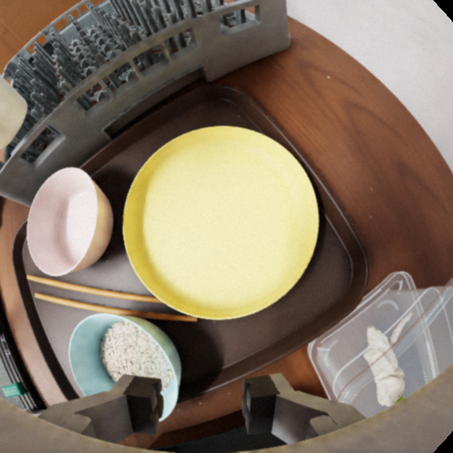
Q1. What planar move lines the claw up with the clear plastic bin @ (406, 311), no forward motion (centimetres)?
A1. 15.0 to the right; 0.8 up

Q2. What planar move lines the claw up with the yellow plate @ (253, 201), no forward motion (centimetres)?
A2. 4.7 to the right; 11.1 up

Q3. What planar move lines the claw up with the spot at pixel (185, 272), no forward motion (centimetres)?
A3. 1.9 to the left; 4.4 up

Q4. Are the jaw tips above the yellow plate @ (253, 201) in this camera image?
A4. no

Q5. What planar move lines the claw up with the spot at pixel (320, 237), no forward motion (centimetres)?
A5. 11.2 to the right; 7.5 up

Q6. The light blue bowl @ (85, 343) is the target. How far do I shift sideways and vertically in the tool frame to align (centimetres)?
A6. 12.7 to the left; 3.8 down

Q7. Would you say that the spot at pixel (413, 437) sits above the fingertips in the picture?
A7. no

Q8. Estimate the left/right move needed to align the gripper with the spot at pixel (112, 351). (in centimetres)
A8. 9.7 to the left

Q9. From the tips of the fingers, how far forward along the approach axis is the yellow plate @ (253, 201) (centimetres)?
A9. 12.3

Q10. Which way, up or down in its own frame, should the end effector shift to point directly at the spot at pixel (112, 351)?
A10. down

